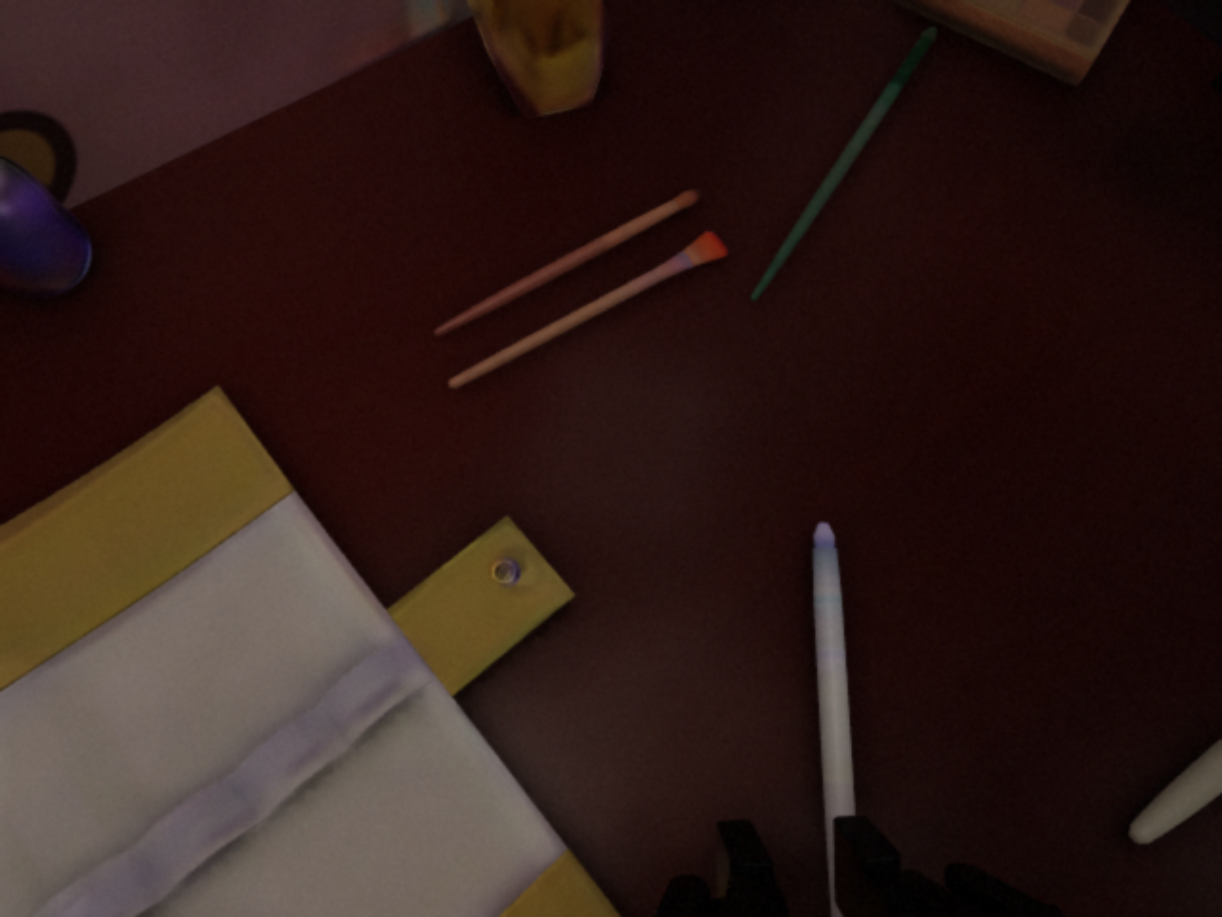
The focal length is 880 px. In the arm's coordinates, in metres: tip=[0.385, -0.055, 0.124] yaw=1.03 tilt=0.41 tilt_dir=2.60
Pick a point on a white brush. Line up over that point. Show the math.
White brush: pixel (835, 801)
Spot straight below the gripper: (747, 859)
Error right in the image ≈ 0.023 m
Error up in the image ≈ 0.013 m
Image right, in the arm's axes = (cos(yaw), sin(yaw)) = (cos(1.03), sin(1.03)) = (0.515, 0.857)
Image up, in the arm's axes = (-sin(yaw), cos(yaw)) = (-0.857, 0.515)
Move = error right × image right + error up × image up = 0.023 × (0.515, 0.857) + 0.013 × (-0.857, 0.515) = (0.001, 0.026) m
New position = tip + move = (0.385, -0.055) + (0.001, 0.026) = (0.386, -0.029) m
Length of the move = √(0.001² + 0.026²) = 0.026 m
Lined up to begin with (within 0.02 m)? 0.026 ≥ 0.02, so no
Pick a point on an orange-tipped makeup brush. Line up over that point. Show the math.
Orange-tipped makeup brush: pixel (709, 247)
Spot straight below the gripper: (747, 859)
Error right in the image ≈ 0.005 m, ignoring height (the point only appears left of the landing spot because of the viewpoint)
Error up in the image ≈ 0.192 m
Image right, in the arm's axes = (cos(yaw), sin(yaw)) = (cos(1.03), sin(1.03)) = (0.515, 0.857)
Image up, in the arm's axes = (-sin(yaw), cos(yaw)) = (-0.857, 0.515)
Move = error right × image right + error up × image up = 0.005 × (0.515, 0.857) + 0.192 × (-0.857, 0.515) = (-0.162, 0.103) m
New position = tip + move = (0.385, -0.055) + (-0.162, 0.103) = (0.223, 0.048) m
Length of the move = √((-0.162)² + 0.103²) = 0.192 m
Lined up to begin with (within 0.02 m)? 0.192 ≥ 0.02, so no
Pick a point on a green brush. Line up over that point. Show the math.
Green brush: pixel (795, 234)
Spot straight below the gripper: (747, 859)
Error right in the image ≈ 0.036 m
Error up in the image ≈ 0.199 m
Image right, in the arm's axes = (cos(yaw), sin(yaw)) = (cos(1.03), sin(1.03)) = (0.515, 0.857)
Image up, in the arm's axes = (-sin(yaw), cos(yaw)) = (-0.857, 0.515)
Move = error right × image right + error up × image up = 0.036 × (0.515, 0.857) + 0.199 × (-0.857, 0.515) = (-0.152, 0.133) m
New position = tip + move = (0.385, -0.055) + (-0.152, 0.133) = (0.233, 0.078) m
Length of the move = √((-0.152)² + 0.133²) = 0.202 m
Lined up to begin with (within 0.02 m)? 0.202 ≥ 0.02, so no
